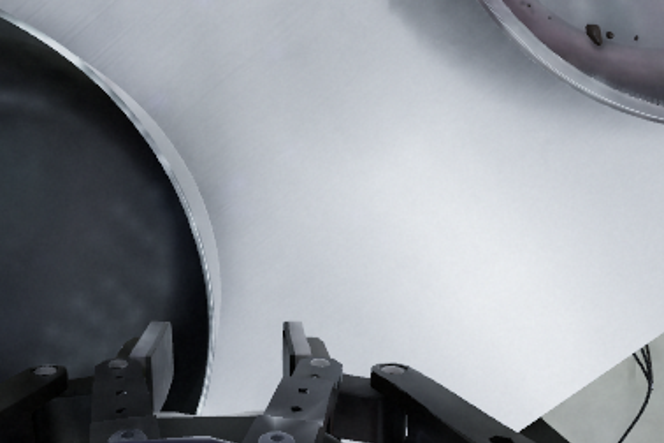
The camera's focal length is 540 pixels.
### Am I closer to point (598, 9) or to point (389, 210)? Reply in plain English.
That would be point (389, 210).

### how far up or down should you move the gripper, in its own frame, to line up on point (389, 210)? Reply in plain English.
Move the gripper 0.038 m up.

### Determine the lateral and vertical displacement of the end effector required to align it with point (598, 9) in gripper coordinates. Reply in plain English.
You'd move 0.186 m right and 0.140 m up.

